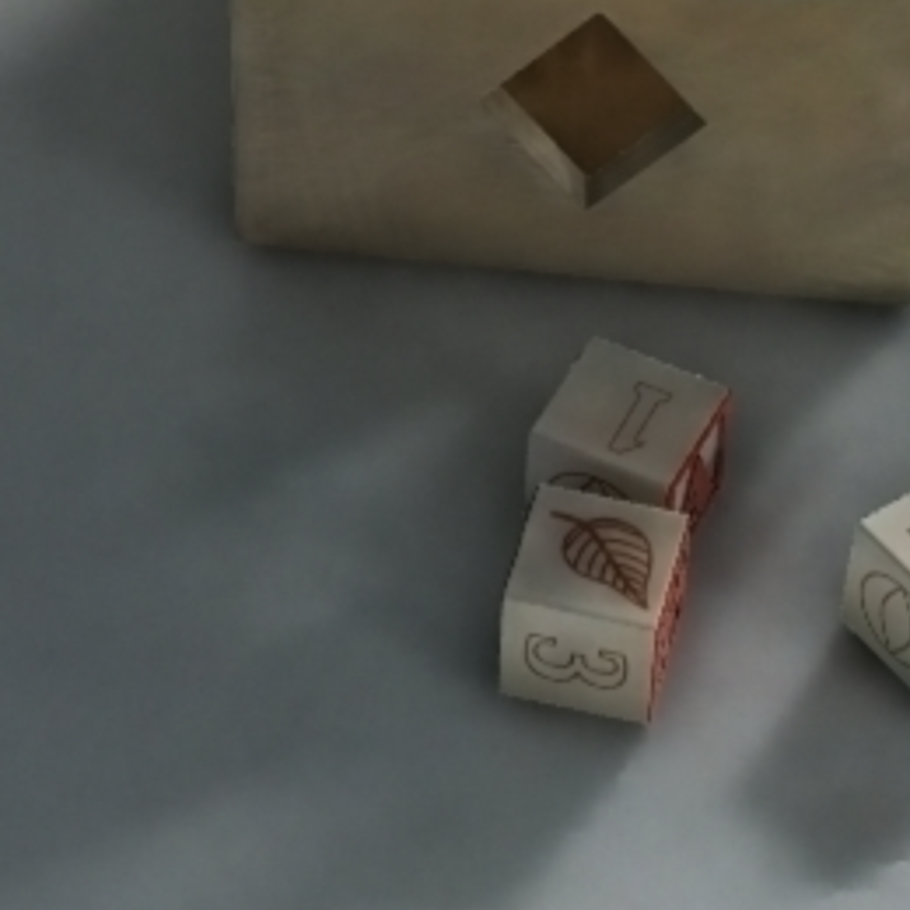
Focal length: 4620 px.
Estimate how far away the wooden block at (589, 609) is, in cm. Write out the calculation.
Actual size ≈ 4.0 cm
Edges: (569, 706), (613, 500)
Apparent size = √((613 - 569)² + (706 - 500)²) = 211 px
Depth = focal length × actual size / apparent size = 4620 × 4.0 / 211 = 87.6 cm
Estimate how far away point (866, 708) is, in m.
0.90
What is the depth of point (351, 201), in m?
0.94
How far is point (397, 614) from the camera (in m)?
0.90
